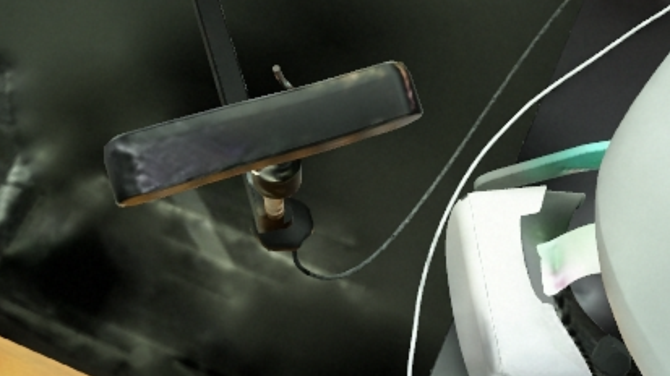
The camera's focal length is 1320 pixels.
Input: Guess how far the headset located at (x=521, y=273) is from the lens. Use meters. No need to be exact. Answer in a sentence.
Output: Its depth is about 0.95 m.
Input: Guess how far pixel (x=575, y=234) is from the lens. Use meters. No need to be exact. Answer in a sentence.
Output: Its depth is about 0.94 m.
Input: Guess how far pixel (x=597, y=136) is from the lens. Use meters. No need to be exact. Answer in a sentence.
Output: Its depth is about 1.12 m.
Input: Guess how far pixel (x=529, y=307) is from the lens. Use meters. No need to be exact. Answer in a sentence.
Output: Its depth is about 0.94 m.
Input: Guess how far pixel (x=518, y=365) is from the lens. Use meters. No need to be exact. Answer in a sentence.
Output: Its depth is about 0.92 m.
Input: Guess how far pixel (x=596, y=133) is from the lens. Use meters. No need to be exact. Answer in a sentence.
Output: Its depth is about 1.12 m.
Input: the depth at pixel (x=570, y=133) (meters)? No need to be exact. Answer in a sentence.
Output: It's about 1.12 m away.
Input: Give me the depth of pixel (x=601, y=217). Use meters. No need to be exact. Tell me briefly.
Output: Maybe 0.39 m.
